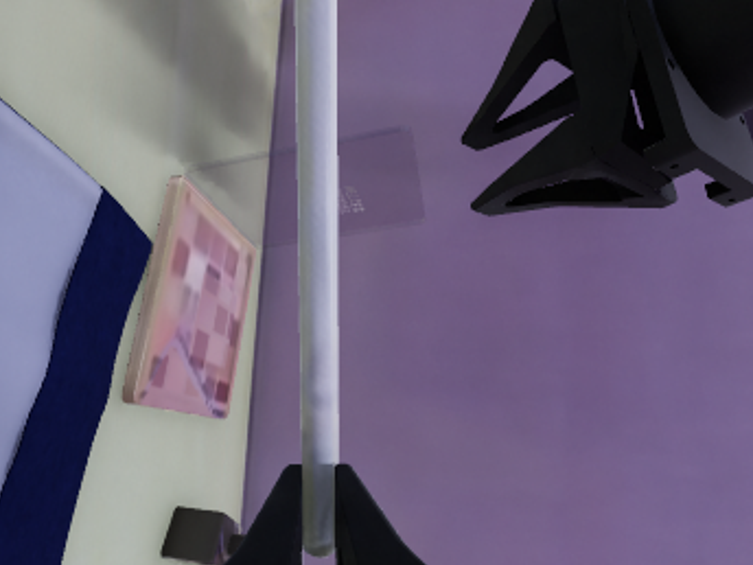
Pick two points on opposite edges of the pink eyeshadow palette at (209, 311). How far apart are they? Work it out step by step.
Physical size ≈ 13.8 cm
Edge pixels: (187, 413), (244, 155)
Apparent size = √((244 − 187)² + (413 − 155)²) = 264 px
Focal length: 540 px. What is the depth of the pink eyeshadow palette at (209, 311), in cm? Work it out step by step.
Distance from the camera = focal length × physical size / apparent size = 540 × 13.8 / 264 = 28.2 cm
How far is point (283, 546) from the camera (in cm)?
7.4
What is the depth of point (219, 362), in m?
0.321
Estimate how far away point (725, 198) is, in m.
0.196
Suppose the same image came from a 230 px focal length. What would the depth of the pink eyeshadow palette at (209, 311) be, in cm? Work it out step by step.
Distance from the camera = focal length × physical size / apparent size = 230 × 13.8 / 264 = 12.0 cm
